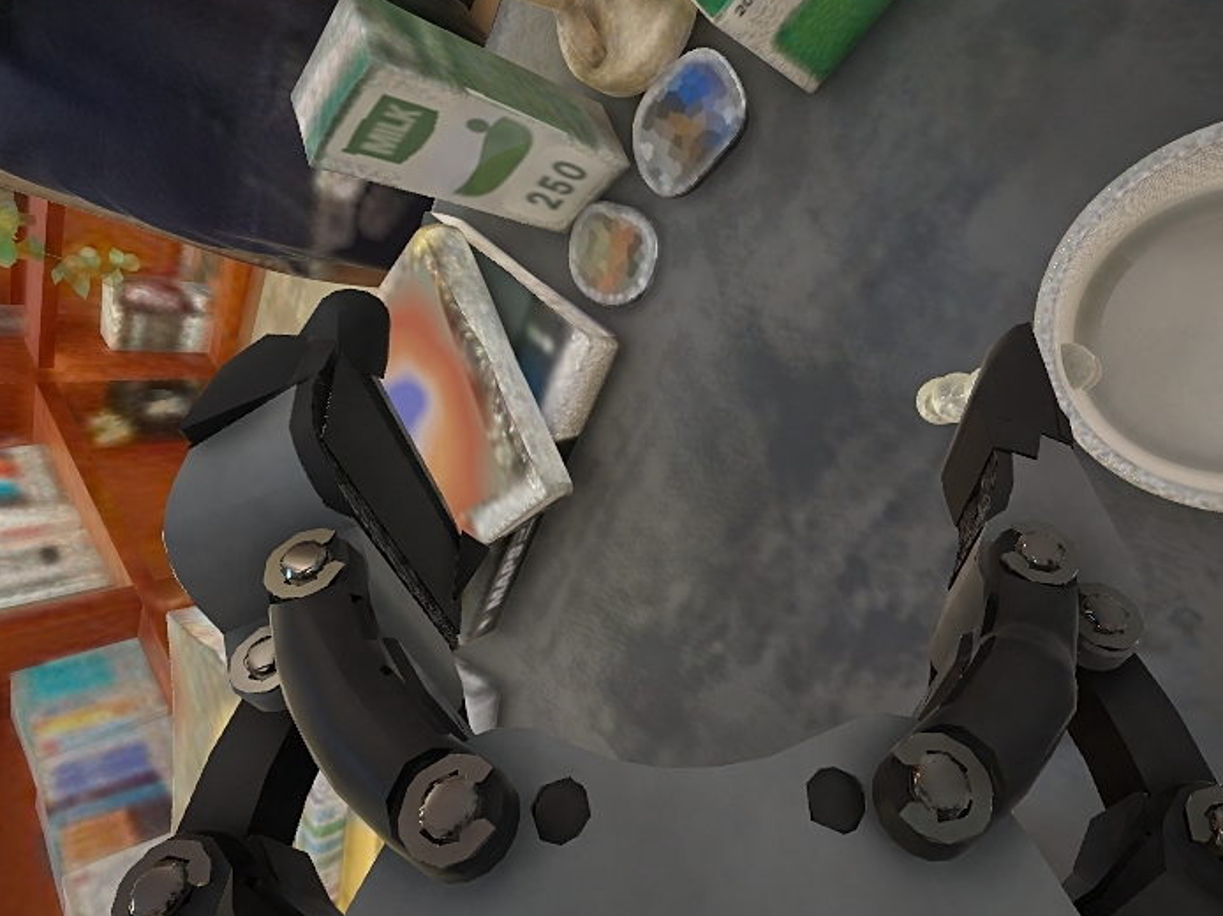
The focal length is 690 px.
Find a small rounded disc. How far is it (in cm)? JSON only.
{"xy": [621, 270], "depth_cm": 34.3}
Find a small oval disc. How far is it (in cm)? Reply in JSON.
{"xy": [679, 145], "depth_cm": 31.7}
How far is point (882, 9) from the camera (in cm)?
25.9
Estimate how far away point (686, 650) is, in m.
0.346
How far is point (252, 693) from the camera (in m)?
0.081
